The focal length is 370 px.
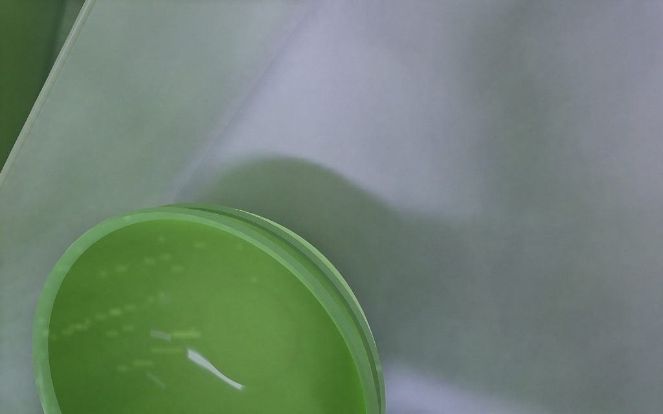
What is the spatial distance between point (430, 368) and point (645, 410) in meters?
0.079

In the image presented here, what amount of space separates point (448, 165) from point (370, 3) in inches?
2.73

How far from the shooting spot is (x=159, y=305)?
0.152 m

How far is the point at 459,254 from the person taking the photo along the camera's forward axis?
147 millimetres

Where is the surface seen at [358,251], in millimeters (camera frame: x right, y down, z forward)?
(12, 19, 158)

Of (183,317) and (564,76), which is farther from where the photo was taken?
(183,317)

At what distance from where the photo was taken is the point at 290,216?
0.163 m

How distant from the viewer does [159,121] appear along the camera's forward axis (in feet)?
0.433

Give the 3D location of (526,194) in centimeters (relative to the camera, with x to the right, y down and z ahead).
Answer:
(7.3, -0.5, 13.7)

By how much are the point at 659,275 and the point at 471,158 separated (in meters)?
0.077

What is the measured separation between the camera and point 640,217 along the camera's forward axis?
0.424 ft

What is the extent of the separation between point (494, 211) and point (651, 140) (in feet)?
0.180

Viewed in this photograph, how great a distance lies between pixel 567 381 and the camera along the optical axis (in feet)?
0.473

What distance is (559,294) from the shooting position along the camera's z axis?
0.459ft

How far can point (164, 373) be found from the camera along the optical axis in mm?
155

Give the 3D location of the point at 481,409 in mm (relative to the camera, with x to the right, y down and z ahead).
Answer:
(63, 86, 155)

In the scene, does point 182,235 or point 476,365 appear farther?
point 476,365

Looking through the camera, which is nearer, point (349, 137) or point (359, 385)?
point (359, 385)

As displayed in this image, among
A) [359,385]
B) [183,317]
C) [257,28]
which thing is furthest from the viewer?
[183,317]

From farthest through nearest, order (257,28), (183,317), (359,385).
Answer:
(183,317)
(257,28)
(359,385)

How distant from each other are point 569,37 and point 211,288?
16.3 cm

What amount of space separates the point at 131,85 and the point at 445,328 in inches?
5.74

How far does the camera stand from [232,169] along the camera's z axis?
0.546 feet
